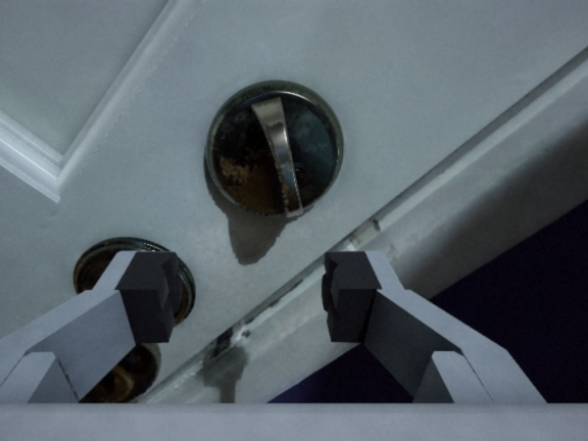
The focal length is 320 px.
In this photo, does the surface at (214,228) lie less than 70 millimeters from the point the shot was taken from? no
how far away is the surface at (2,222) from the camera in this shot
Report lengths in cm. 15.3 centimeters
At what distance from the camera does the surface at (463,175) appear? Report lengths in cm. 15.9 centimeters
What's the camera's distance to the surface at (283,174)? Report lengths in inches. 4.7 inches
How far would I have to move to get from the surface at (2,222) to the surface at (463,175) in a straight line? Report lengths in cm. 23.2 centimeters
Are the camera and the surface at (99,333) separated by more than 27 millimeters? yes
